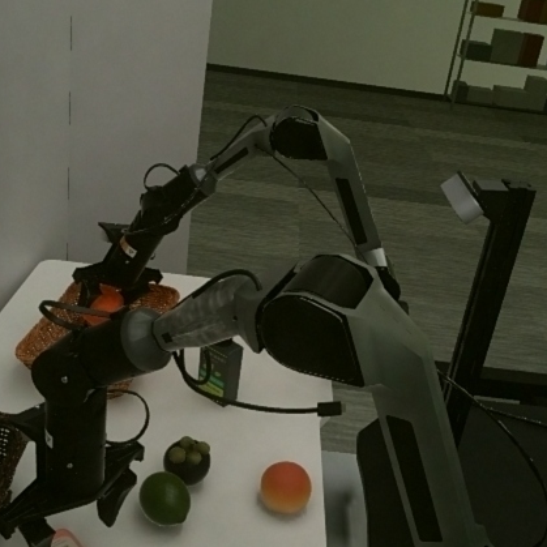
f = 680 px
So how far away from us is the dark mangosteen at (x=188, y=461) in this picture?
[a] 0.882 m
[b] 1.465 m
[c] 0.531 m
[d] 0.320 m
[a] 0.882 m

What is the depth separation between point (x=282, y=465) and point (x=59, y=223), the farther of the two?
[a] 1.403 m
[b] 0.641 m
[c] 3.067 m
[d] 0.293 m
[b] 0.641 m

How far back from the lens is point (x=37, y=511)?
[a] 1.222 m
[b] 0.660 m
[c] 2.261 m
[b] 0.660 m

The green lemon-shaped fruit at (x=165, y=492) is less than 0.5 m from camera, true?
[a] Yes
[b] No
[b] No

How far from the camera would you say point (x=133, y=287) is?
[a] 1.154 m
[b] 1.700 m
[a] 1.154 m

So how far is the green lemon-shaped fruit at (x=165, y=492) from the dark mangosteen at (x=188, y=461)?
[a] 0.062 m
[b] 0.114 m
[a] 0.062 m

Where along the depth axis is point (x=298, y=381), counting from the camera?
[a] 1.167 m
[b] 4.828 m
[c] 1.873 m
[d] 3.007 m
[a] 1.167 m

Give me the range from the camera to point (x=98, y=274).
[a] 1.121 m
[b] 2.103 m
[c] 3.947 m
[a] 1.121 m

